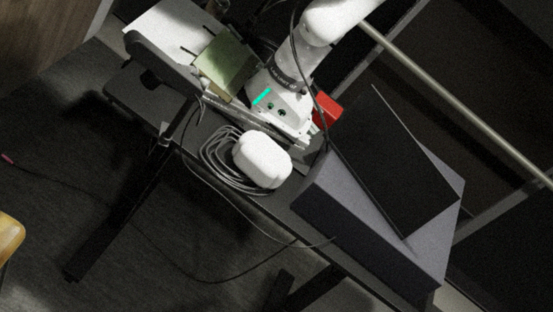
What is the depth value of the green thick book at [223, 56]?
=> 1.63m
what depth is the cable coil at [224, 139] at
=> 1.56m
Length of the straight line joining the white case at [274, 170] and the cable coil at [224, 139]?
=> 0.17m
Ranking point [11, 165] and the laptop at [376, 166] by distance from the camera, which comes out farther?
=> point [11, 165]
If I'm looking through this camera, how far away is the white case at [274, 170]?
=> 1.47m
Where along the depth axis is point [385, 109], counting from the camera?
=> 1.46m
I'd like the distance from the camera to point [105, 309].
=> 2.12m
